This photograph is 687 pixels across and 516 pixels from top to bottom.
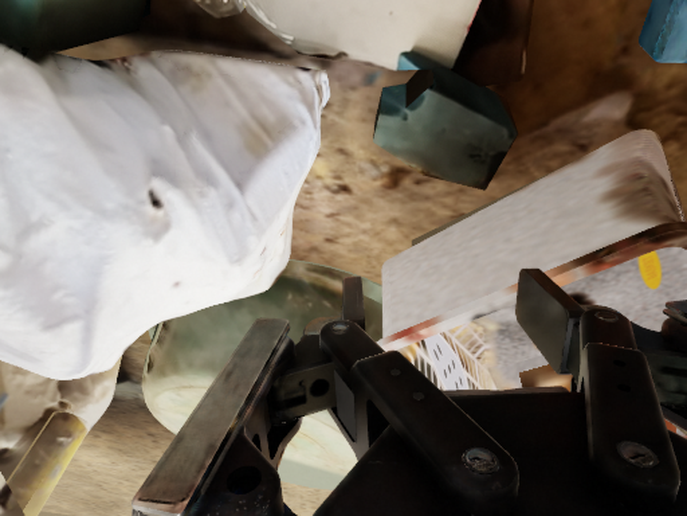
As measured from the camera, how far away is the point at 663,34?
37.1 cm

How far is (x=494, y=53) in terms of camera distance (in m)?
0.420

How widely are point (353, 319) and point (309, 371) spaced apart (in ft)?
0.074

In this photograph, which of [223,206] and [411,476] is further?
[223,206]

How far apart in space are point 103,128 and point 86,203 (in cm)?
5.9

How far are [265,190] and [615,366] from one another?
0.347 metres

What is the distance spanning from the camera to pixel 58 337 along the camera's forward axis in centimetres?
35.8

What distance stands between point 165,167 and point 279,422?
27.7cm

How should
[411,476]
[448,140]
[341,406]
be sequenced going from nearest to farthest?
[411,476], [341,406], [448,140]

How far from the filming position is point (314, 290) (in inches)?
26.73

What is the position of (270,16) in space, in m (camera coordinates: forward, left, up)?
(0.398, 0.067, 0.220)

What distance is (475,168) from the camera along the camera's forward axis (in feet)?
1.491

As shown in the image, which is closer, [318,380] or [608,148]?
[318,380]

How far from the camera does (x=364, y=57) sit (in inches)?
16.28

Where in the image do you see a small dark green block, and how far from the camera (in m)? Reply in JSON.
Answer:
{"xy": [431, 139], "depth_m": 0.439}

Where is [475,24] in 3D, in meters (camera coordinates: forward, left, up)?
(0.404, -0.123, 0.216)

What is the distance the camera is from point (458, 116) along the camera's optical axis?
414 mm

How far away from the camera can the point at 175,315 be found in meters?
0.542
